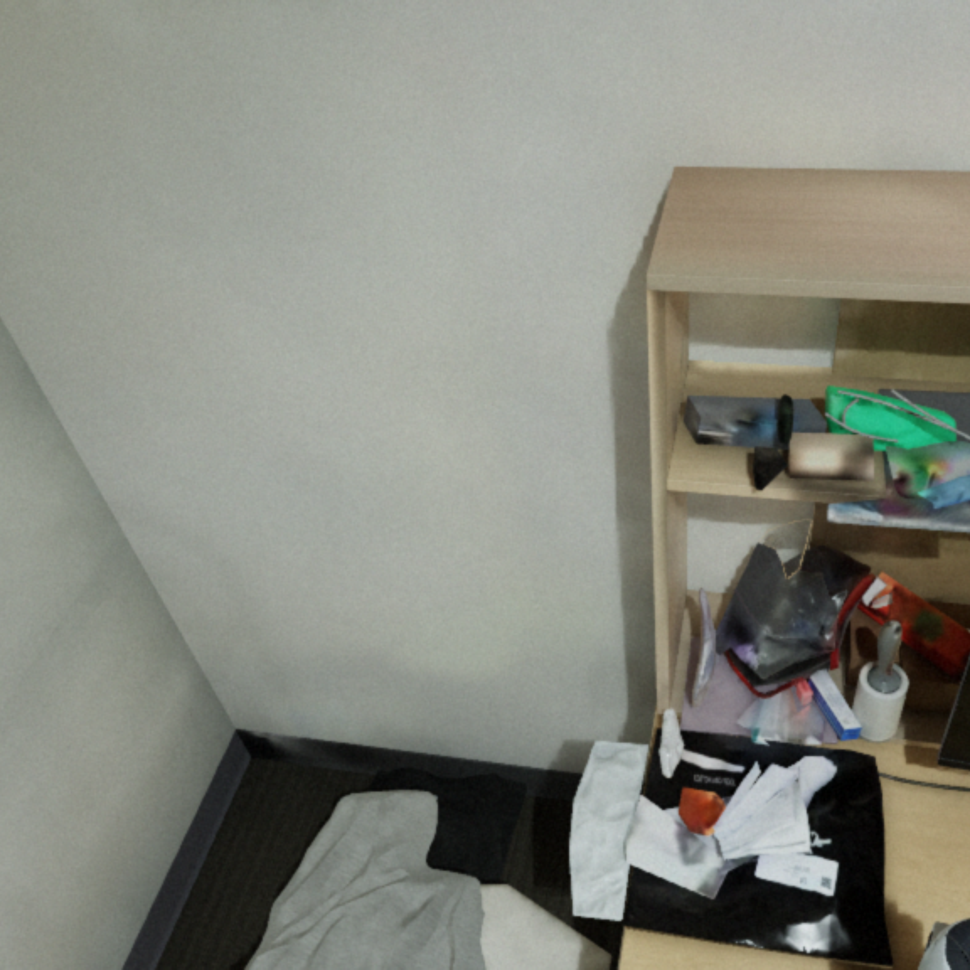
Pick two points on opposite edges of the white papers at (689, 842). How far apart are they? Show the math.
Actual size ≈ 24.3 cm
Endpoints: (626, 861), (806, 809)
Size in pixels = sqrt((806 - 626)^2 + (861 - 809)^2) = 187 px
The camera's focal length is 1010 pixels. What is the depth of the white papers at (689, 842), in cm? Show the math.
Depth = focal length * actual size / size in pixels = 1010 * 24.3 / 187 = 131.2 cm
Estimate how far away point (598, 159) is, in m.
1.181
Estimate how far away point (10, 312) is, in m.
1.539
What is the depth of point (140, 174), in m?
1.317
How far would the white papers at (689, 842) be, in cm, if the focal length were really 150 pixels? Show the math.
Depth = focal length * actual size / size in pixels = 150 * 24.3 / 187 = 19.5 cm
